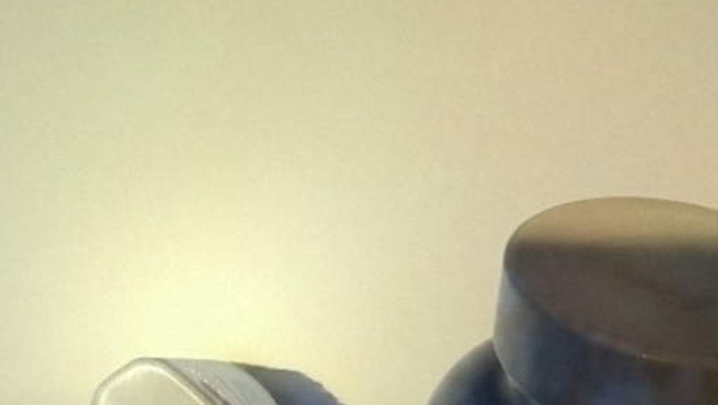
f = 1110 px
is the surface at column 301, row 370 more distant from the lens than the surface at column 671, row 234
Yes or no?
Yes

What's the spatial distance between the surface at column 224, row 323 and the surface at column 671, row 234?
272 mm

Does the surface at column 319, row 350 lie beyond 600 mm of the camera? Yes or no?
No

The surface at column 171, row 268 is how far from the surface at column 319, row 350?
60 mm

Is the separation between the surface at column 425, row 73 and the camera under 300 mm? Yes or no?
No

